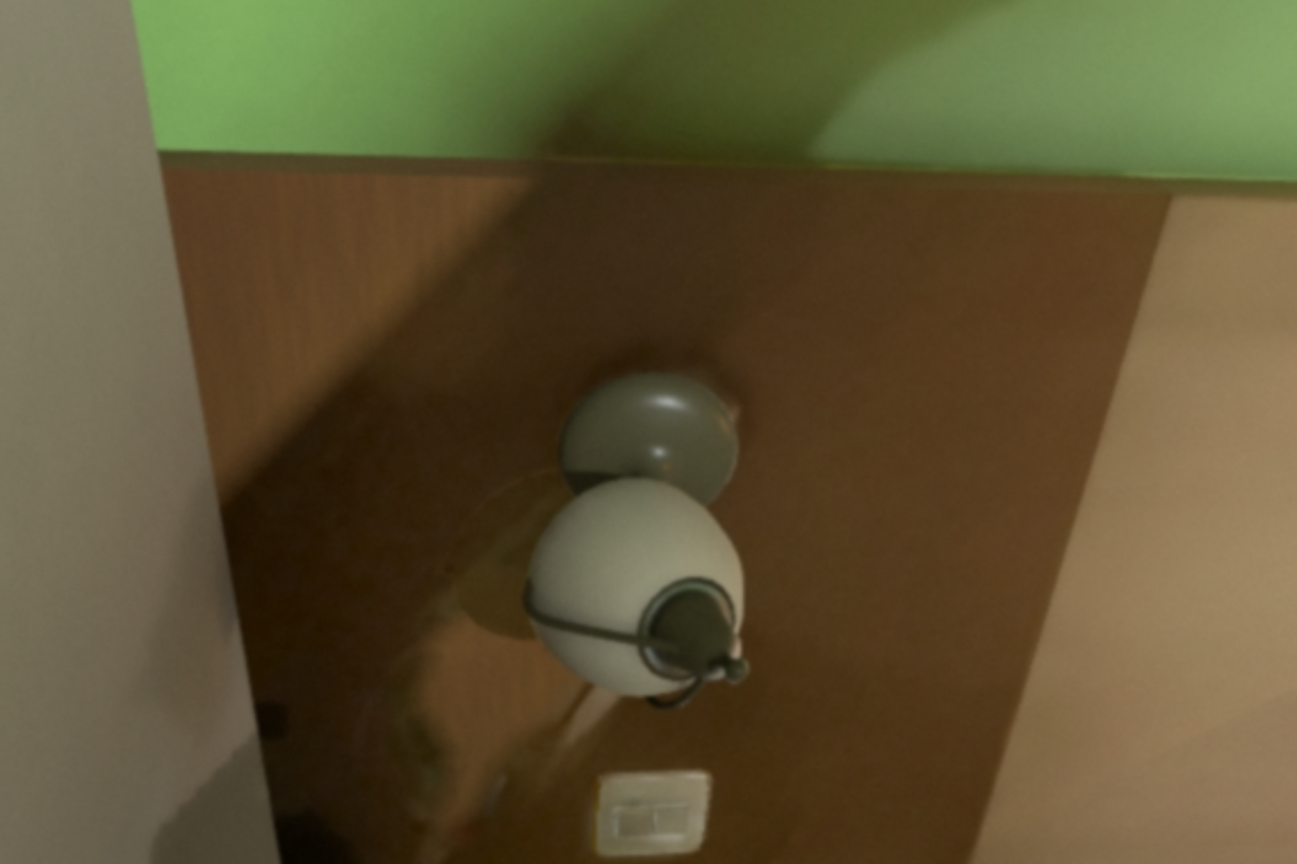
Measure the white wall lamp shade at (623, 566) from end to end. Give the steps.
Real size ≈ 12.0 cm
Endpoints: (590, 487), (682, 704)
Apparent size = √((682 − 590)² + (704 − 487)²) = 236 px
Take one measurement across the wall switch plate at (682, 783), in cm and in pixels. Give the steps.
Real size ≈ 8.6 cm
Endpoints: (592, 815), (708, 810)
Apparent size = √((708 − 592)² + (815 − 810)²) = 116 px
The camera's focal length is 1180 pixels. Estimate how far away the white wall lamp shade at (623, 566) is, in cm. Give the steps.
Depth = focal length × real size ÷ apparent size = 1180 × 12.0 ÷ 236 = 60.0 cm
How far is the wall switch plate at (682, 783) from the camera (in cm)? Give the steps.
Depth = focal length × real size ÷ apparent size = 1180 × 8.6 ÷ 116 = 87.5 cm
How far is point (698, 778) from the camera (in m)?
0.86
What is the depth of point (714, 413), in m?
0.69
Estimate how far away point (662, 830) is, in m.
0.88
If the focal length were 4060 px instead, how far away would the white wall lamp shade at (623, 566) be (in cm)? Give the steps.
Depth = focal length × real size ÷ apparent size = 4060 × 12.0 ÷ 236 = 206.4 cm
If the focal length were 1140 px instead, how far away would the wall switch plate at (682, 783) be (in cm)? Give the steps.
Depth = focal length × real size ÷ apparent size = 1140 × 8.6 ÷ 116 = 84.5 cm
